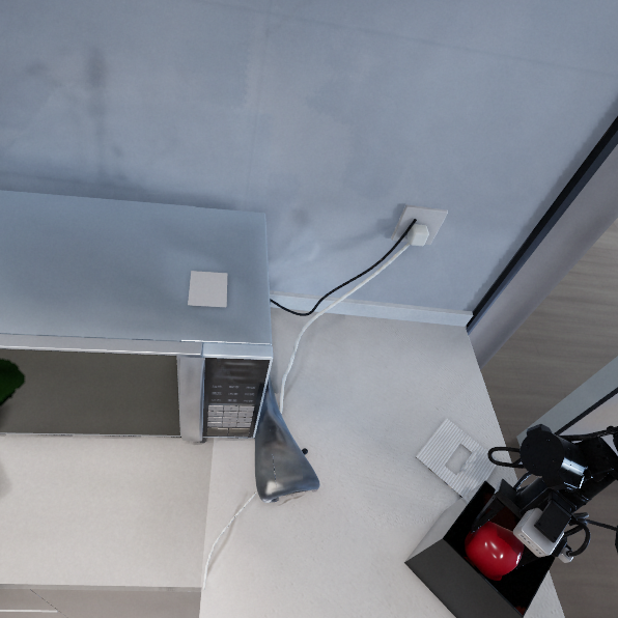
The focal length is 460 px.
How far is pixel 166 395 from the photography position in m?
0.700

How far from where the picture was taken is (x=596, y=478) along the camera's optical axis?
603 mm

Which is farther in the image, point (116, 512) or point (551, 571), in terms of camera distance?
point (551, 571)

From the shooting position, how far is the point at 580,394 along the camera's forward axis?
1.719 m

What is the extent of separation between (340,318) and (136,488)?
582mm

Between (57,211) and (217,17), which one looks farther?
(57,211)

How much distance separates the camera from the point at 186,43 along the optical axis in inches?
25.97

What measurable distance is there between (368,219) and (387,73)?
278 millimetres

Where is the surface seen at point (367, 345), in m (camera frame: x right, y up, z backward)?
(0.133, -0.086, -1.077)

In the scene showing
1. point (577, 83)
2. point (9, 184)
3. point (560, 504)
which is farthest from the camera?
point (9, 184)

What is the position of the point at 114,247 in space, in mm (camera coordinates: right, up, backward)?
(-317, 100, -730)

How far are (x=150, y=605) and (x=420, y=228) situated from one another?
3.080 ft

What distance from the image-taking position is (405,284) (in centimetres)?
107.4

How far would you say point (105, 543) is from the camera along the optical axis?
0.700m

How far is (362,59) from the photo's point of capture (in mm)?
696

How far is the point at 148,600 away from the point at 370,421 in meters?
0.565

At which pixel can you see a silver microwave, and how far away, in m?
[134, 312], 0.653 m

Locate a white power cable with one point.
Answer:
(419,237)

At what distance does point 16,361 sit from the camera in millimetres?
600
